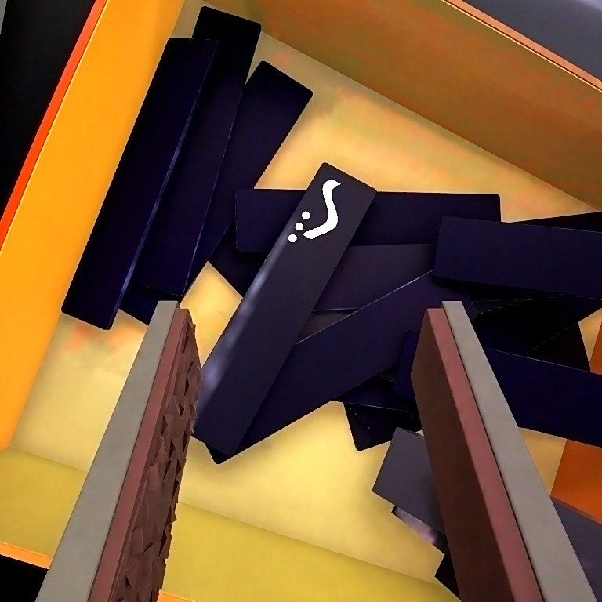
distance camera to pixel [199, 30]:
173 mm
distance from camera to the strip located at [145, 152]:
164 mm
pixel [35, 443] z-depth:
162 mm
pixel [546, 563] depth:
52 mm
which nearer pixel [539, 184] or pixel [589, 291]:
Pixel [589, 291]
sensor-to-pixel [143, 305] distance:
163 mm
